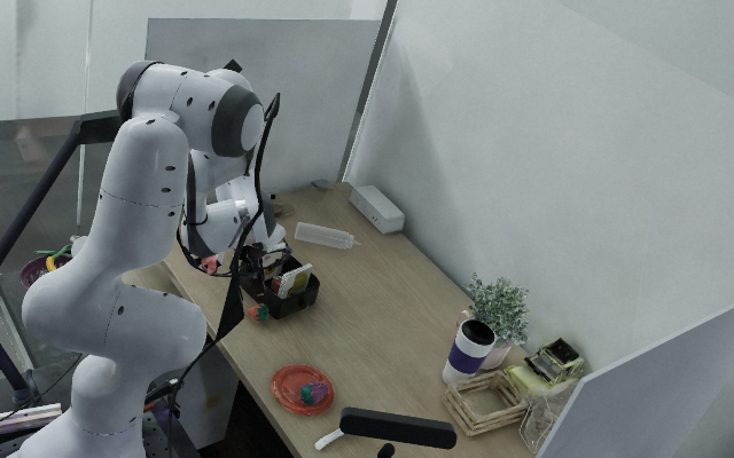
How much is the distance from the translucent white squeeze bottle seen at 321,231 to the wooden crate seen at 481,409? 0.66 m
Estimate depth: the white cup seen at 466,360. 1.60 m
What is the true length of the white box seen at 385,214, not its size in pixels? 0.19 m
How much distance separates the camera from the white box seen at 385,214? 2.11 m
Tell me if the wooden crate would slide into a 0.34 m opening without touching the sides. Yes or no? Yes
